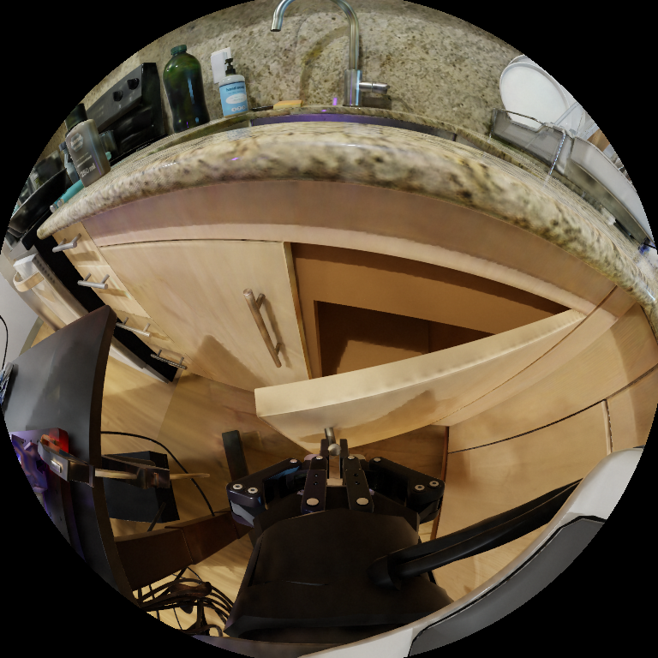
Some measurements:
Quick one: depth of the grey dish rack located at 497,129 in mm? Format: JSON
Answer:
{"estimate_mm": 298}
Which is nearer to us in this shot, the green bottle located at 194,104 or the cabinet door located at 409,391? Format: JSON
Answer:
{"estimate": "cabinet door"}
Find the distance between the point at 170,121 and the narrow drawer located at 86,254. Answer in mm. Format: JSON
Answer:
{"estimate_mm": 636}
i need the depth for the narrow drawer located at 86,254
Answer in mm. Format: JSON
Answer:
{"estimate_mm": 286}
